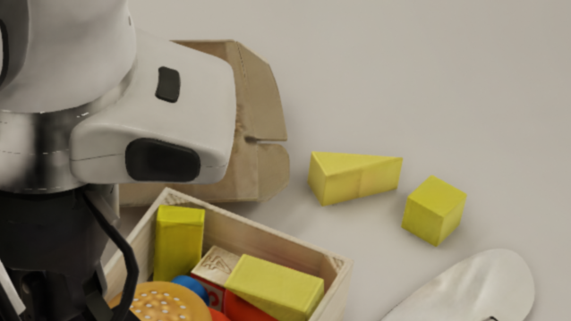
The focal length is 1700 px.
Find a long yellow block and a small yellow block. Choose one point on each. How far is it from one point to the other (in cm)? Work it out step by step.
Long yellow block: at (289, 285), depth ≈ 103.8 cm
Small yellow block: at (438, 212), depth ≈ 113.6 cm
Offset across the image ≈ 11.3 cm
Depth offset = 113.6 - 103.8 = 9.8 cm
Total distance = √(offset across the image² + depth offset²) = √(11.3² + 9.8²) = 15.0 cm
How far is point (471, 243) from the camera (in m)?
1.160
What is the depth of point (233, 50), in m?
1.211
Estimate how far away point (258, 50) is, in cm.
128.8
